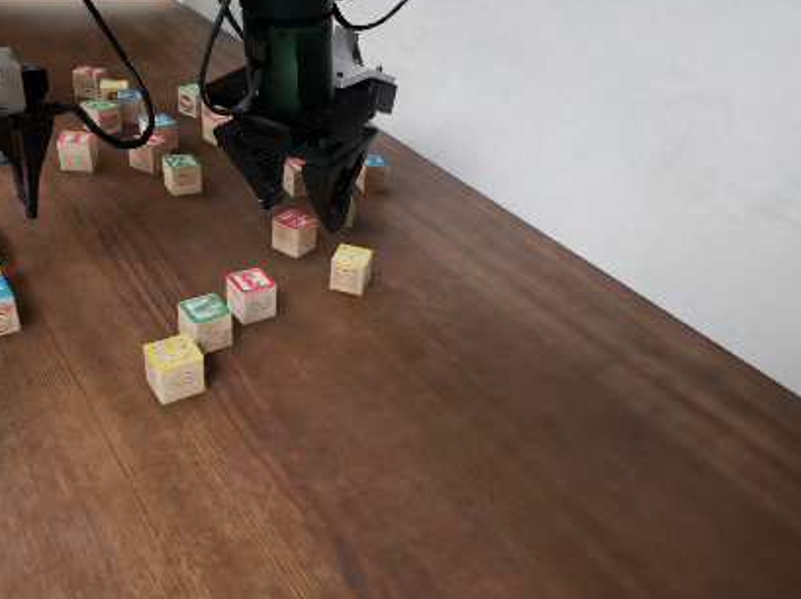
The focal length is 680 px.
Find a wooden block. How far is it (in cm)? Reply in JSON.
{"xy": [253, 282], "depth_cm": 53.8}
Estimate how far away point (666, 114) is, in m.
0.604
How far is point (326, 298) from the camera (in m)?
0.587
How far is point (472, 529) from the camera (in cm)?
41.7
